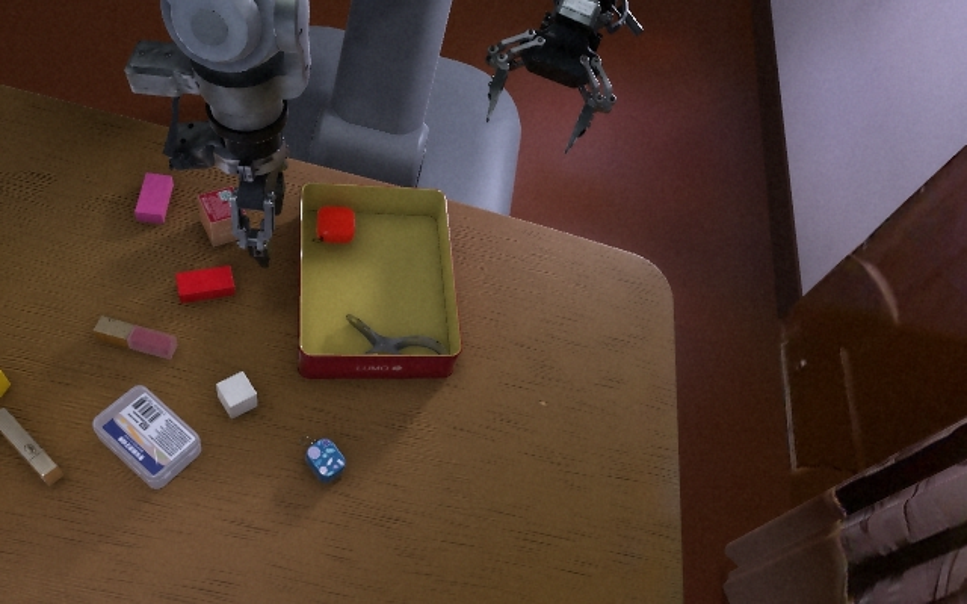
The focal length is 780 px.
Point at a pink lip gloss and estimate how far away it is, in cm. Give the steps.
Pixel: (148, 340)
Endpoints: (95, 326), (176, 348)
Span in the image = sqrt((176 - 95)^2 + (348 - 326)^2) = 84 px
Actual span ≈ 8.5 cm
Distance from the camera = focal length * actual span / span in the image = 780 * 8.5 / 84 = 78.9 cm
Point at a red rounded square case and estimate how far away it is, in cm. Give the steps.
Pixel: (328, 231)
Endpoints: (317, 224), (355, 224)
Span in the image = 355 - 317 = 38 px
Actual span ≈ 4.6 cm
Distance from the camera = focal length * actual span / span in the image = 780 * 4.6 / 38 = 94.4 cm
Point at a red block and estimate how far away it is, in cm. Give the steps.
Pixel: (213, 281)
Endpoints: (178, 288), (232, 280)
Span in the image = sqrt((232 - 178)^2 + (288 - 280)^2) = 55 px
Actual span ≈ 5.8 cm
Distance from the camera = focal length * actual span / span in the image = 780 * 5.8 / 55 = 82.3 cm
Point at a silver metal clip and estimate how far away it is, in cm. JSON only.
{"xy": [386, 349], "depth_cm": 88.5}
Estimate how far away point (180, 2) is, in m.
0.557
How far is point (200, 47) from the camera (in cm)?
57.6
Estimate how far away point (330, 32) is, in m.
1.622
